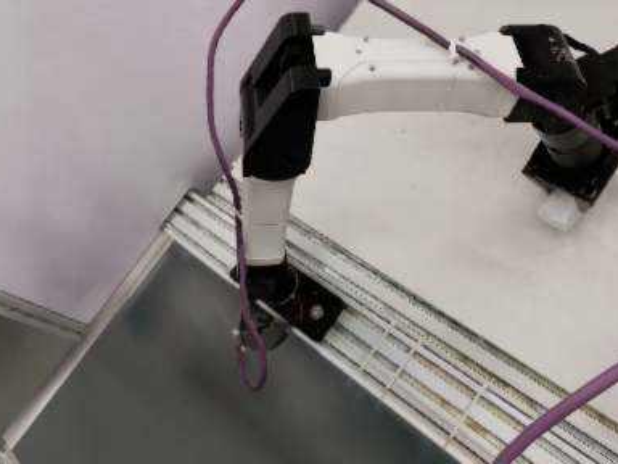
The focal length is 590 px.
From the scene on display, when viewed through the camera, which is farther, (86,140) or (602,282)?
(86,140)

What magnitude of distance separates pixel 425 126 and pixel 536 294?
1.049 feet

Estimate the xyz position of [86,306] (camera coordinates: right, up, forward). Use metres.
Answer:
(-0.397, -0.133, 1.051)

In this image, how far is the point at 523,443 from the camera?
0.949ft

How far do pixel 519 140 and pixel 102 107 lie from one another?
0.626m

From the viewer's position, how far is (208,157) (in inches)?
43.26

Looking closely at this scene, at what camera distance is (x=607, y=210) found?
0.739 meters

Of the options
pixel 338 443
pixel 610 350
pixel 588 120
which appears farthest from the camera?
pixel 338 443

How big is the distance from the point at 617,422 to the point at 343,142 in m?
0.563

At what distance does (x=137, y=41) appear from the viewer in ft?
2.963

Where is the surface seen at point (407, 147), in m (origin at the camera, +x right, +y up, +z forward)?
(0.154, 0.132, 0.911)

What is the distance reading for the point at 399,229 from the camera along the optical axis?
85.6cm

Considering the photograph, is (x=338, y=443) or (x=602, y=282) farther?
(x=338, y=443)

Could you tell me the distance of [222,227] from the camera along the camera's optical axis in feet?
3.319

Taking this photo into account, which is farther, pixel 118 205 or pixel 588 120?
pixel 118 205

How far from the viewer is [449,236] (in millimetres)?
817

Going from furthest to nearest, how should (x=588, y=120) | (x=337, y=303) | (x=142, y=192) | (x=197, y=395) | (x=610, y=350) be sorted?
1. (x=142, y=192)
2. (x=197, y=395)
3. (x=337, y=303)
4. (x=610, y=350)
5. (x=588, y=120)

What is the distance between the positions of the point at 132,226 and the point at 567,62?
0.774 meters

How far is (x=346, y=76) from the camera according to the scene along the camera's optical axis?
0.479m

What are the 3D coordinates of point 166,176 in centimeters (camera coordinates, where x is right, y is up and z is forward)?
(-25.4, 9.9, 105.1)

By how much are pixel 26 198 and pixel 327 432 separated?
0.559 meters

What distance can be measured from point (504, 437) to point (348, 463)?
196mm

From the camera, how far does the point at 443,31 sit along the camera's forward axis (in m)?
0.980
